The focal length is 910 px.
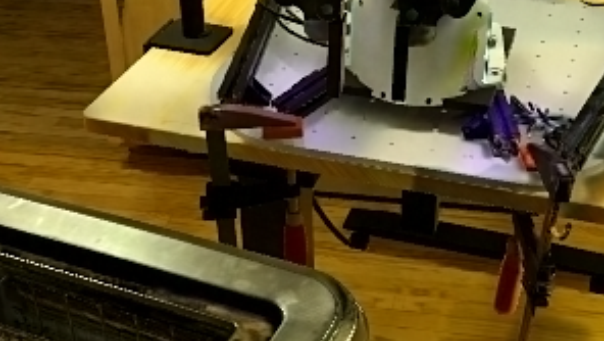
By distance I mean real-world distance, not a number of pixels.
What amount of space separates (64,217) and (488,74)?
60.4 cm

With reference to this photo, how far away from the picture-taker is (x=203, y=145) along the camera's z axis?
96.0 centimetres

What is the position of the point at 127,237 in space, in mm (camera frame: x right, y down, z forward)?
(-86, 33, 450)

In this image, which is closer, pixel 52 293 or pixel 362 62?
pixel 52 293

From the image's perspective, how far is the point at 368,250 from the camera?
7.426ft

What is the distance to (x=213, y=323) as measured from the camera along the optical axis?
420mm

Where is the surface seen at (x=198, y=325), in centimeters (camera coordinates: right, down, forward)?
(-4.8, 7.2, 42.8)

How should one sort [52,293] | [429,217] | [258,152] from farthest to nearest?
[429,217]
[258,152]
[52,293]

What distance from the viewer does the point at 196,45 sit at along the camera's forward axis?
1.118m

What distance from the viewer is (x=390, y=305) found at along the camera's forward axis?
2.086 m

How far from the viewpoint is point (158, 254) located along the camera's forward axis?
0.439 meters

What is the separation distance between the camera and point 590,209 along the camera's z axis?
84.4 cm

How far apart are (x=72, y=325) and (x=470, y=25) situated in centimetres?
57.4

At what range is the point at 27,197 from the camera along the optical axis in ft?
1.595

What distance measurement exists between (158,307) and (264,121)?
50.0 cm

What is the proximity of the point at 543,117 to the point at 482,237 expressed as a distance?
4.193 ft

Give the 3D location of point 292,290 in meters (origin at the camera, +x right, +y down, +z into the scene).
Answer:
(-0.004, 0.054, 0.412)

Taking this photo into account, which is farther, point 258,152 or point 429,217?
point 429,217

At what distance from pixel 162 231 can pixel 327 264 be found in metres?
1.779

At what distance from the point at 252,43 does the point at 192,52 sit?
8.4 cm

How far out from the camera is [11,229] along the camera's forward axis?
1.522ft

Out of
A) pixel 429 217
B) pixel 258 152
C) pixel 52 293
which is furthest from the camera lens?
pixel 429 217
